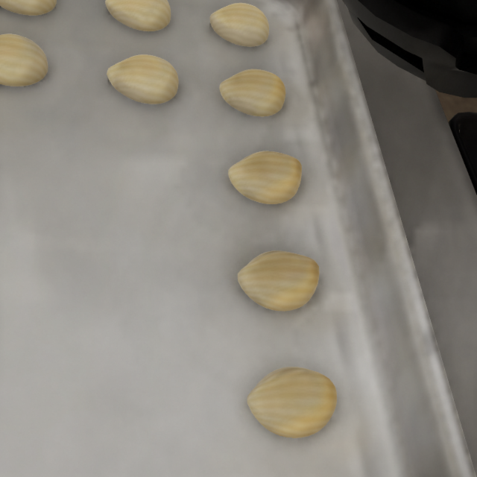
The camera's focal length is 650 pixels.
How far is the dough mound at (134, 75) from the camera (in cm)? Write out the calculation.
Real size ~ 3.7 cm
Edge pixels: (108, 69), (178, 86)
Size in pixels = sqrt((178 - 108)**2 + (86 - 69)**2) = 72 px
Depth = focal length * real size / size in pixels = 650 * 3.7 / 72 = 33.4 cm
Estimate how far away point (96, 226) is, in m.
0.29
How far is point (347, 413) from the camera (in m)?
0.27
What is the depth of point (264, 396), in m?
0.26
